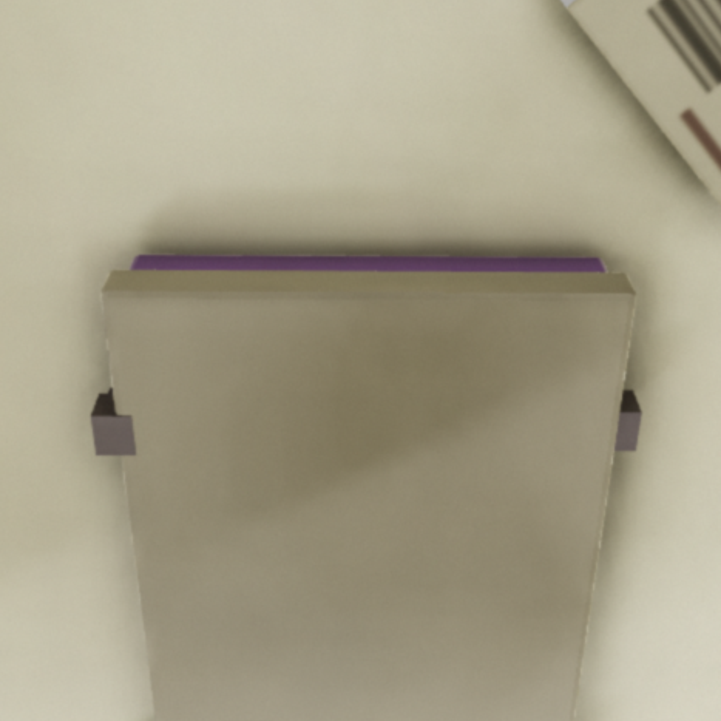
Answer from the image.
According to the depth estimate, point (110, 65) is 11.5 cm from the camera.
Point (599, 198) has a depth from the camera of 12.2 cm.
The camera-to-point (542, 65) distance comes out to 11.5 cm.
